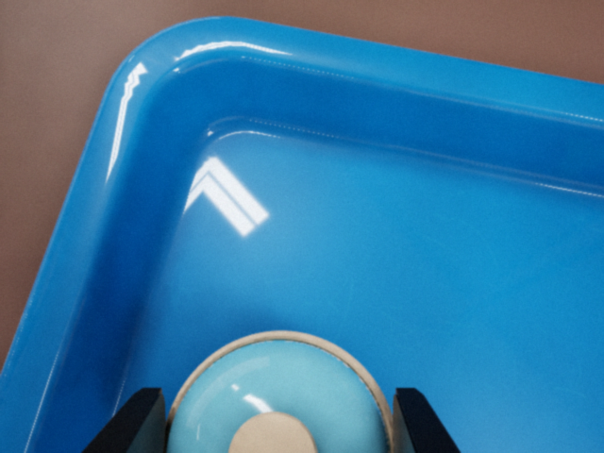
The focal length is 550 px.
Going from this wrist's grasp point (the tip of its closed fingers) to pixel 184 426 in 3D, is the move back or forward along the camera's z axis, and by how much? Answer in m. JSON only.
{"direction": "back", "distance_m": 0.020}

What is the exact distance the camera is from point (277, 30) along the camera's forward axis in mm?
196

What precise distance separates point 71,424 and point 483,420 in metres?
0.136

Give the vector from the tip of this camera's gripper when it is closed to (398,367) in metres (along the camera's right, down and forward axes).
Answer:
(0.041, -0.005, 0.036)

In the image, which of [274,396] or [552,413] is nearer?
[274,396]

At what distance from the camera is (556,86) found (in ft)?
0.616

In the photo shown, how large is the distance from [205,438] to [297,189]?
106mm

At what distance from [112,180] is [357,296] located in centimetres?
9.4

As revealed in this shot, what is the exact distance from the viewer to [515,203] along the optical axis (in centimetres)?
21.2

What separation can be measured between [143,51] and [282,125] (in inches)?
2.31

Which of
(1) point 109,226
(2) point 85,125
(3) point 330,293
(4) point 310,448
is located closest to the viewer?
(4) point 310,448

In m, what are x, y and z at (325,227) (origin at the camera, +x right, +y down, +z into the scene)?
(0.009, 0.001, 0.210)

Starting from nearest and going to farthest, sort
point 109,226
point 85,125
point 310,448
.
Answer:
1. point 310,448
2. point 109,226
3. point 85,125

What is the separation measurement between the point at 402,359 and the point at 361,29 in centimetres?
14.0

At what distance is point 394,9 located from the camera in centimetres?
24.2

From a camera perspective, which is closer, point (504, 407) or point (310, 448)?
point (310, 448)

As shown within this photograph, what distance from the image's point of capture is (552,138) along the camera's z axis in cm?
19.4

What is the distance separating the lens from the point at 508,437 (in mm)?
188

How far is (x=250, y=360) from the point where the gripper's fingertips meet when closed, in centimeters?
2.6

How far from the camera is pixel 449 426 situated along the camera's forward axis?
0.189m

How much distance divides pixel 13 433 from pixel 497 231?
0.174 meters

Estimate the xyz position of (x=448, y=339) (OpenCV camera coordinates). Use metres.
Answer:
(0.052, 0.040, 0.198)

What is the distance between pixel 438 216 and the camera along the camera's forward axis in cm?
21.1

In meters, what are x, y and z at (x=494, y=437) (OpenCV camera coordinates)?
(0.066, 0.072, 0.188)

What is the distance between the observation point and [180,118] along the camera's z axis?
0.207 metres

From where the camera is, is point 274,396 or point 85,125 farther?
point 85,125

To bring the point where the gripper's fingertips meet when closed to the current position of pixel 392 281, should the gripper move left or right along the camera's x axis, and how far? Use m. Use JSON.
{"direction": "right", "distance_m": 0.040}
